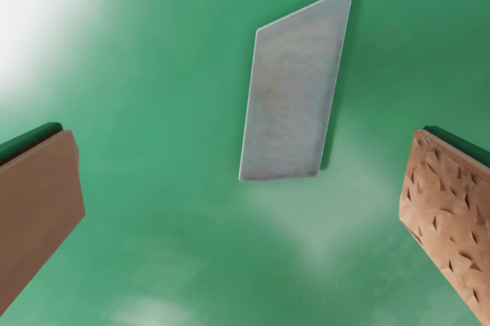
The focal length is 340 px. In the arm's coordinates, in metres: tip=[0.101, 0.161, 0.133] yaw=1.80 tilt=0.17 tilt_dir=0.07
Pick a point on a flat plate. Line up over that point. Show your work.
Flat plate: at (315, 43)
Going straight down, the gripper lands at: (247, 91)
Error right in the picture ≈ 0.026 m
Error up in the picture ≈ 0.022 m
Picture right, in the arm's axes = (cos(yaw), sin(yaw)) = (cos(1.80), sin(1.80)) = (-0.227, 0.974)
Picture up, in the arm's axes = (-sin(yaw), cos(yaw)) = (-0.974, -0.227)
Move = error right × picture right + error up × picture up = 0.026 × (-0.227, 0.974) + 0.022 × (-0.974, -0.227) = (-0.027, 0.020) m
Target = tip + move = (0.101, 0.161) + (-0.027, 0.020) = (0.074, 0.181) m
Distance to move = √((-0.027)² + 0.020²) = 0.034 m
Lined up before the move (within 0.02 m)? 0.034 ≥ 0.02, so no
